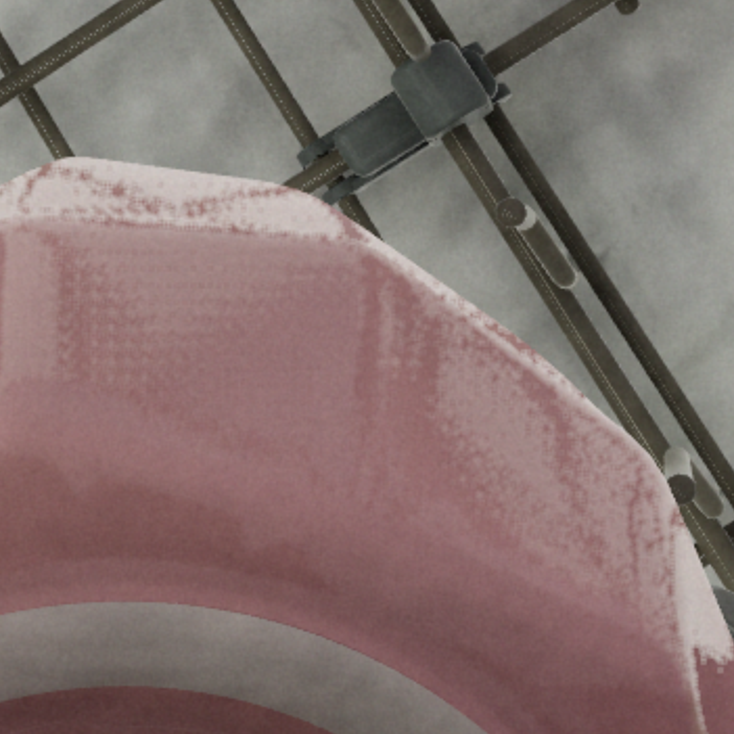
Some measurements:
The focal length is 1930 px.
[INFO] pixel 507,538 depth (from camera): 89 millimeters
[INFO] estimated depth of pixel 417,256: 372 millimeters
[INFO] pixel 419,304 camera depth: 111 millimeters
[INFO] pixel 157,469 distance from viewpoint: 83 millimeters
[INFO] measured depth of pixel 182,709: 83 millimeters
